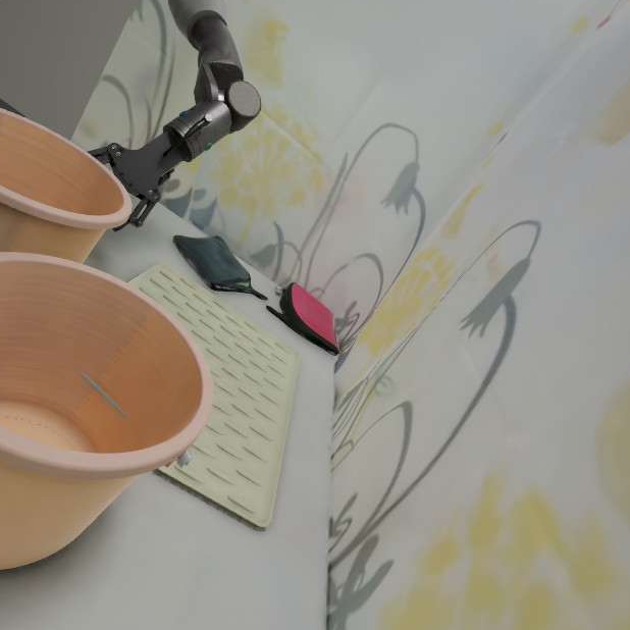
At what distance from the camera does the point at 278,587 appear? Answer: Approx. 44.6 cm
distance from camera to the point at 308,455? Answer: Approx. 63.6 cm
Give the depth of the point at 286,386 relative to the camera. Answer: Approx. 72.8 cm
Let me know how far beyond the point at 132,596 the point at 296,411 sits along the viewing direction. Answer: Approx. 34.4 cm
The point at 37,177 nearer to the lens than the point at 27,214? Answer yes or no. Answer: No
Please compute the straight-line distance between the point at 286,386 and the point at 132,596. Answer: Approx. 39.9 cm
